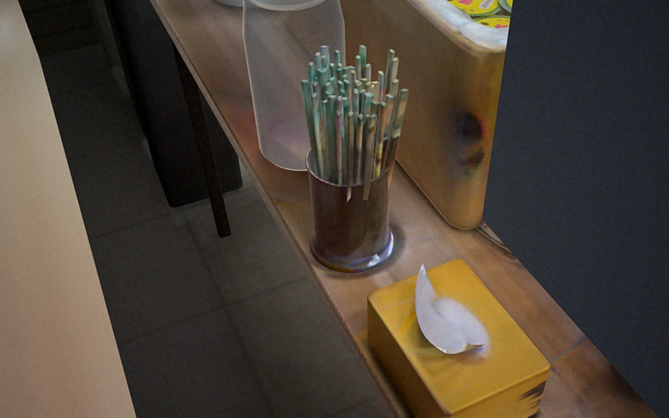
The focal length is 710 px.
Pixel (217, 220) or pixel (419, 387), which one's closer?
pixel (419, 387)
closer to camera: pixel (333, 174) or the yellow tissue box @ (436, 348)?
the yellow tissue box @ (436, 348)
How far is the thin wrapped sticks @ (364, 142) from where the picture was taken? Give it in cm. Round it.
68 centimetres
How far back from the lens is pixel (394, 372)? Give it in cm. Round it.
67 centimetres
How far away from the viewer does pixel (479, 64) sit? Give it in cm. Round it.
68 centimetres
Tell me the distance between the camera and pixel (477, 23). Give it in cm. Round it.
70 centimetres
